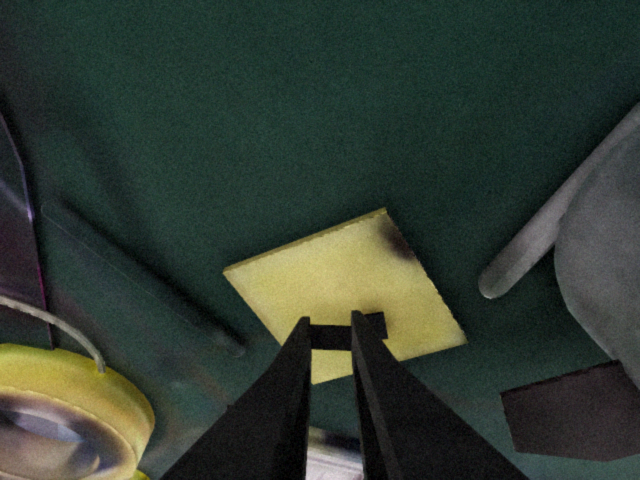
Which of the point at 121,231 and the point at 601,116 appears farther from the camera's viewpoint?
the point at 121,231

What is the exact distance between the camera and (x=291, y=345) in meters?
0.090

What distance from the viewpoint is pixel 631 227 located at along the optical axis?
0.247 feet

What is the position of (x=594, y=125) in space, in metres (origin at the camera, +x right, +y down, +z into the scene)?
(0.084, -0.035, 0.100)

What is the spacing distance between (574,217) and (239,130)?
102 millimetres

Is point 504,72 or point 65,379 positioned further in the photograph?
point 65,379

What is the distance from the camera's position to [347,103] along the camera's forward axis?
3.83 inches

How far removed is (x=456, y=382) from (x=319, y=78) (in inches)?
6.03

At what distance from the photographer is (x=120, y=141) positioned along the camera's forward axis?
10.3cm

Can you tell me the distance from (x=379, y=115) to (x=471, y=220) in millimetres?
51

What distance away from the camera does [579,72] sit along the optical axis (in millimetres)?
93

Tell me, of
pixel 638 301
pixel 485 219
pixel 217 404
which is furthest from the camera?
pixel 217 404

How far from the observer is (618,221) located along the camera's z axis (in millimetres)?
79

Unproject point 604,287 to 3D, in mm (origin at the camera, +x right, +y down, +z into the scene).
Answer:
(72, 12, 82)

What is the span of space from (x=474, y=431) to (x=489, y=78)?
91 millimetres

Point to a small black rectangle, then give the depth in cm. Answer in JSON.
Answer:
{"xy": [336, 333], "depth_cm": 10.9}

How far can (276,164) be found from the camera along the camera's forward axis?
0.107m

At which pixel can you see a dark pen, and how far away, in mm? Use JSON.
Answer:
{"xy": [220, 338], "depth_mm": 138}

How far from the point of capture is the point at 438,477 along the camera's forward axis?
45 mm
